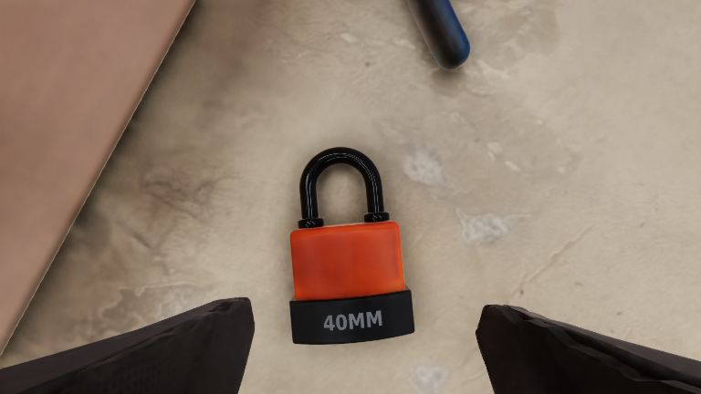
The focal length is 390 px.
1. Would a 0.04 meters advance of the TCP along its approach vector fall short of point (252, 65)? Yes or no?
Yes.
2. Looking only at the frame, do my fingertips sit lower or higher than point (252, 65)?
In the frame, the fingertips appear lower than point (252, 65).
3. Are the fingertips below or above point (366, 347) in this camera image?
The fingertips appear above point (366, 347) in the camera image.
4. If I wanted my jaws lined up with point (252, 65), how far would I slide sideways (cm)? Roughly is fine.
Looks like 4 centimeters left.
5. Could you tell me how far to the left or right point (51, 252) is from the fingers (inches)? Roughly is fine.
Roughly 5 inches left.
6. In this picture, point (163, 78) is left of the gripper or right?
The answer is left.
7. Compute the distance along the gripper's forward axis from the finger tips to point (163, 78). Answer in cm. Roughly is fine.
Roughly 9 centimeters ahead of the tips.
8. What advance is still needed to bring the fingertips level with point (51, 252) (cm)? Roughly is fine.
4 centimeters forward.
